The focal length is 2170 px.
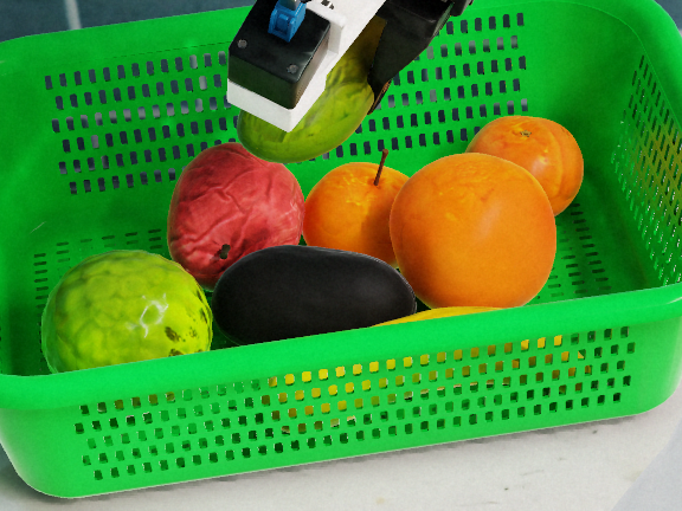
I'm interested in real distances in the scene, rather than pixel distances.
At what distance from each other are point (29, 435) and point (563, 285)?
279 mm

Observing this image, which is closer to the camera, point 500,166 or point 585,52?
point 500,166

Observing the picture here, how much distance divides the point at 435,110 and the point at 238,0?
120 millimetres

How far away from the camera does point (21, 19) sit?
3.752 feet

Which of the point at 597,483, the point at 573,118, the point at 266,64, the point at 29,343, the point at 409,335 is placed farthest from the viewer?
the point at 573,118

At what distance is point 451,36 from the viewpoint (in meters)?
1.09

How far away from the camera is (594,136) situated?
3.630ft

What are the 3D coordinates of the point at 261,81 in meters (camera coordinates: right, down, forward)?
(-0.030, -0.066, 0.818)

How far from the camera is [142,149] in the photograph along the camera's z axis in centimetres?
109.5

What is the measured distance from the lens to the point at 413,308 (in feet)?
3.30

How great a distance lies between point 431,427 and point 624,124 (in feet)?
0.69

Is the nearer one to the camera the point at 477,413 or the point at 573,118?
the point at 477,413

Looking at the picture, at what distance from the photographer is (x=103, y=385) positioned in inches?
34.34

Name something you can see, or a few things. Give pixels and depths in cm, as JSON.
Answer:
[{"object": "large orange", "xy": [456, 226], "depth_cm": 98.7}]

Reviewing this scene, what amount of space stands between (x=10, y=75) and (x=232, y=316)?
0.582ft

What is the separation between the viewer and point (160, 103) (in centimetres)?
108.4

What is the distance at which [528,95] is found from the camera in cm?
110.9

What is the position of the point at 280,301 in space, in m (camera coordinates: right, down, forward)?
(-0.028, 0.021, 0.985)
